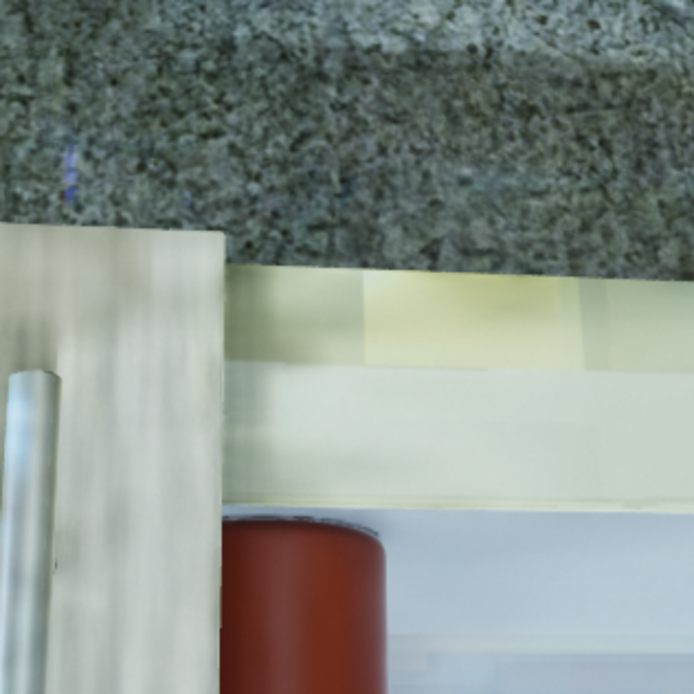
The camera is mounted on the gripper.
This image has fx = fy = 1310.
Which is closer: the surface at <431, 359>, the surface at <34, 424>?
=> Of the surface at <34, 424> and the surface at <431, 359>, the one nearer the lens is the surface at <34, 424>.
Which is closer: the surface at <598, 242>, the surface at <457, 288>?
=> Of the surface at <457, 288> and the surface at <598, 242>, the one nearer the lens is the surface at <457, 288>.
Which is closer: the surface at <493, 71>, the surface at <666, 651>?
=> Of the surface at <666, 651> and the surface at <493, 71>, the one nearer the lens is the surface at <666, 651>.
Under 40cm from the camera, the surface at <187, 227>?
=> No.
